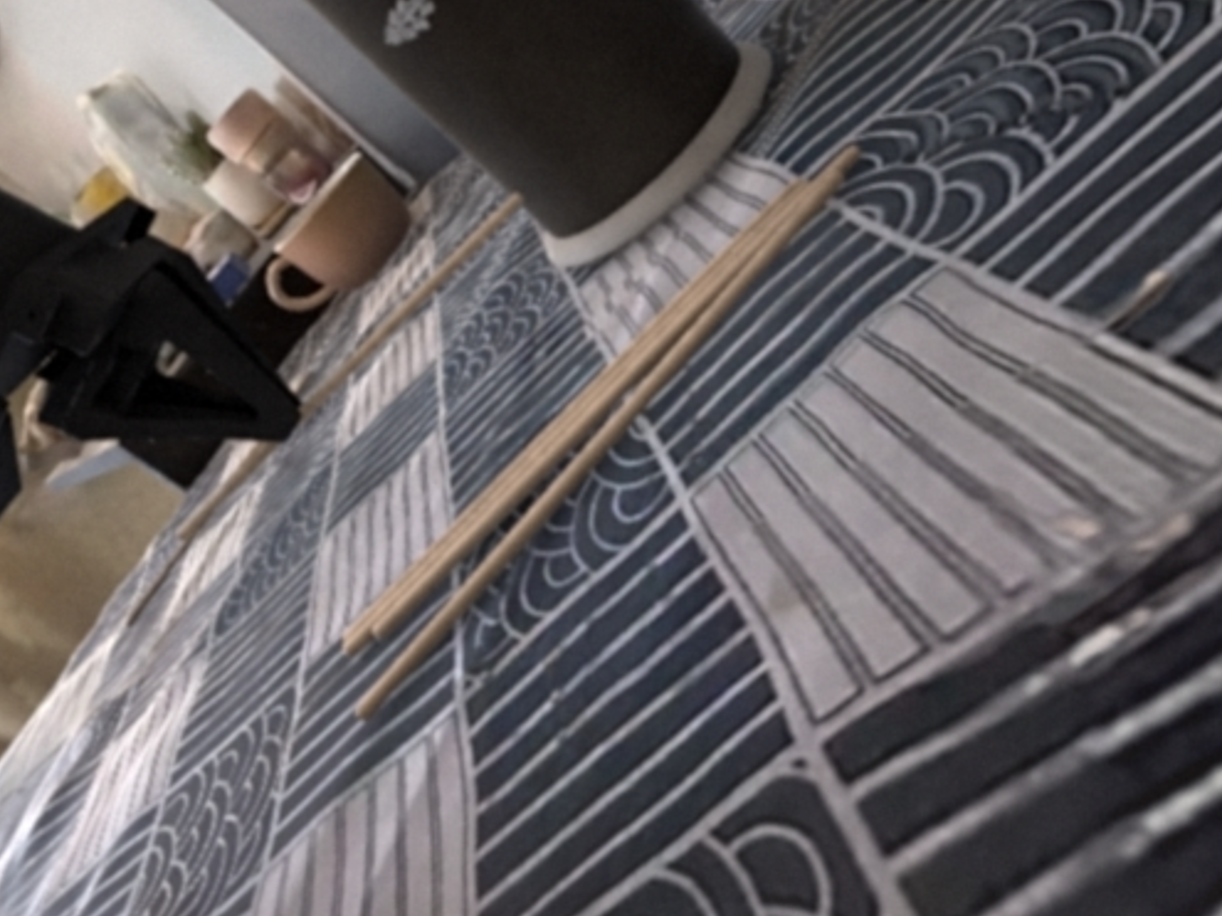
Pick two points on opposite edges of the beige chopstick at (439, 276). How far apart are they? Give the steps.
Physical span ≈ 12.0 cm
Edge pixels: (301, 415), (520, 196)
Apparent span = √((520 - 301)² + (415 - 196)²) = 310 px
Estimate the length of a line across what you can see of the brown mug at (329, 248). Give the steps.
Physical span ≈ 13.1 cm
Edge pixels: (277, 301), (392, 186)
Apparent span = √((392 - 277)² + (301 - 186)²) = 163 px
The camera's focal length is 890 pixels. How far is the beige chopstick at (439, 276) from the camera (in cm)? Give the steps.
Distance from the camera = focal length × physical span / apparent span = 890 × 12.0 / 310 = 34.5 cm
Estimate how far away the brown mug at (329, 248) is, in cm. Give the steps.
Distance from the camera = focal length × physical span / apparent span = 890 × 13.1 / 163 = 71.5 cm
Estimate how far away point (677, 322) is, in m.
0.255
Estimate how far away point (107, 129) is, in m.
0.928
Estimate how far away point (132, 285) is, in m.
0.302
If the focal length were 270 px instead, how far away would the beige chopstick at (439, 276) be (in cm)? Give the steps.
Distance from the camera = focal length × physical span / apparent span = 270 × 12.0 / 310 = 10.5 cm
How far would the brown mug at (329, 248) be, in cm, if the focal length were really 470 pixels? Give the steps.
Distance from the camera = focal length × physical span / apparent span = 470 × 13.1 / 163 = 37.8 cm
